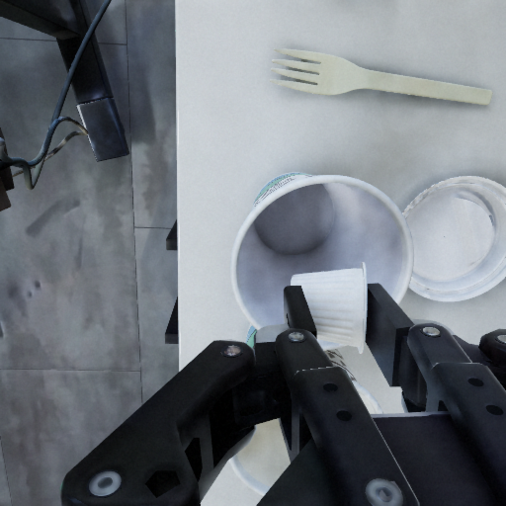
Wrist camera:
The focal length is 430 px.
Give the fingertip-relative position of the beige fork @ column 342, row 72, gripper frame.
right 3 centimeters / up 10 centimeters / forward 15 centimeters
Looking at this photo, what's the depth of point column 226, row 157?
approx. 30 centimeters
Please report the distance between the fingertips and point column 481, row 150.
approx. 21 centimeters
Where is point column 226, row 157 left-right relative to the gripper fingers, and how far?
left 4 centimeters
